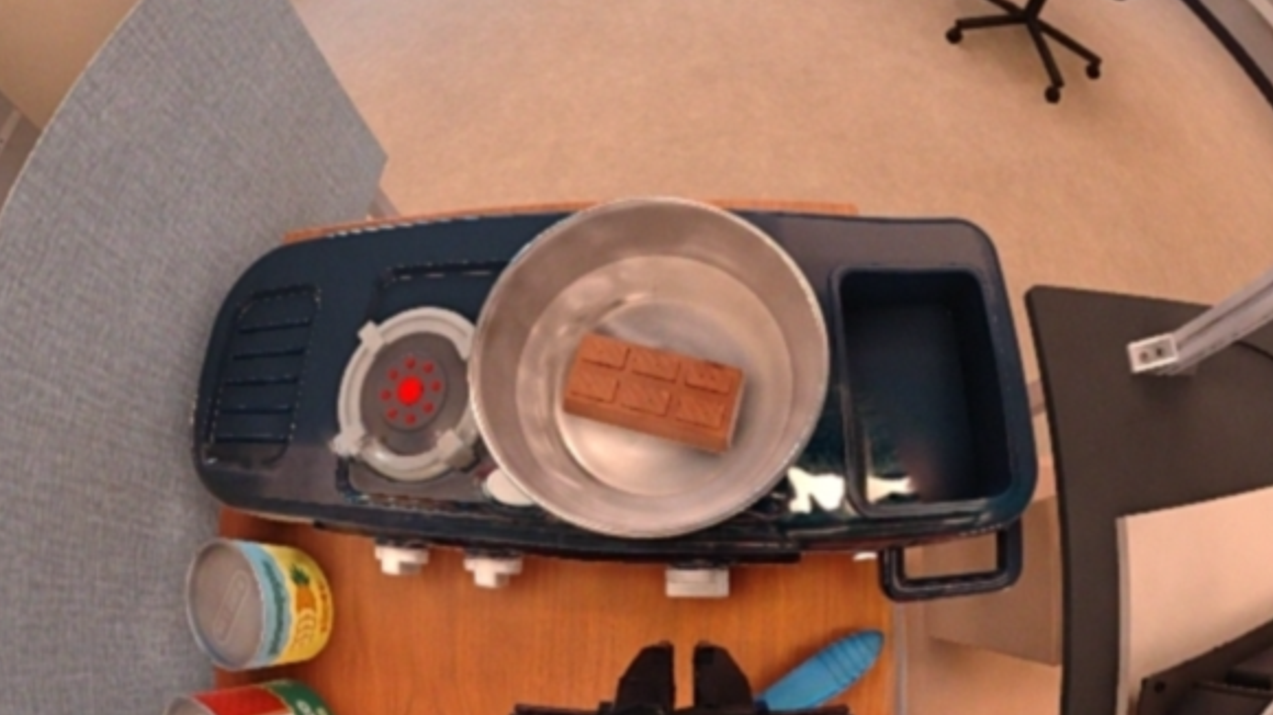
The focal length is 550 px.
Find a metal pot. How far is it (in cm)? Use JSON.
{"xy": [734, 290], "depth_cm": 21.7}
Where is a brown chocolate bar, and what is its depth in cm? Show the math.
Pixel: (622, 398)
Endpoints: (570, 370), (737, 412)
Span in pixels = sqrt((737 - 570)**2 + (412 - 370)**2) = 172 px
Real span ~ 6.5 cm
Depth = focal length * real span / span in pixels = 550 * 6.5 / 172 = 20.8 cm
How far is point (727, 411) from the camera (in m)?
0.201
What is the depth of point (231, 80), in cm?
23.3
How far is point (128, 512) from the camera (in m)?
0.179
